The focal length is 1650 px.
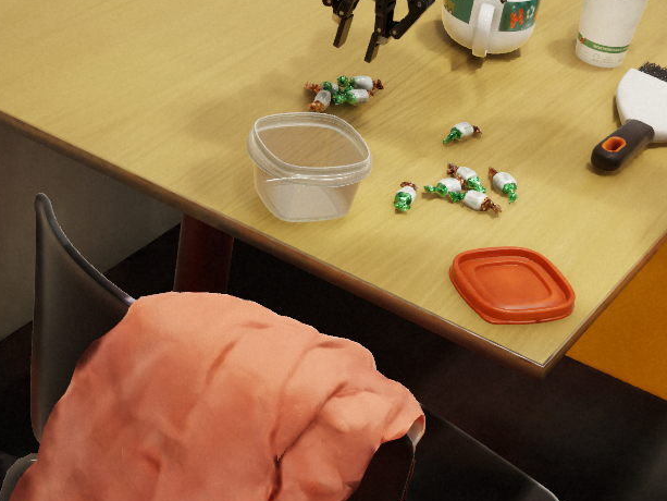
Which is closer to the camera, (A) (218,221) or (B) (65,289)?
(B) (65,289)

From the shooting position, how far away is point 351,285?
1.599 metres

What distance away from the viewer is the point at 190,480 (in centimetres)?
131.3

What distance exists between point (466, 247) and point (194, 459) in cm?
47.2

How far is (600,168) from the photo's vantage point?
6.068 feet

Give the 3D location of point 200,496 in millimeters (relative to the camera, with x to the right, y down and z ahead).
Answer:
(-106, 195, 1310)

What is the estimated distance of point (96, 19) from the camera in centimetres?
197.2

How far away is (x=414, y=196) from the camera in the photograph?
5.634 feet

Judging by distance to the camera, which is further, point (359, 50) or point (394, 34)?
point (359, 50)

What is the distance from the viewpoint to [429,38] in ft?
6.821

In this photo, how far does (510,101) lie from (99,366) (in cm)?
78.1

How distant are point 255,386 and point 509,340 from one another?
0.347m

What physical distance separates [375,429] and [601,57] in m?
0.923

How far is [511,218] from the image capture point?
173.7cm

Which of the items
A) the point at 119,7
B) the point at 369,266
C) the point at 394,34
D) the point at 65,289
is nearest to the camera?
the point at 65,289

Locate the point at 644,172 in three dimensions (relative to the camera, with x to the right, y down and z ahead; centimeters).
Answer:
(35.4, -8.9, 187.2)

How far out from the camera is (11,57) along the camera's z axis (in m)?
1.856
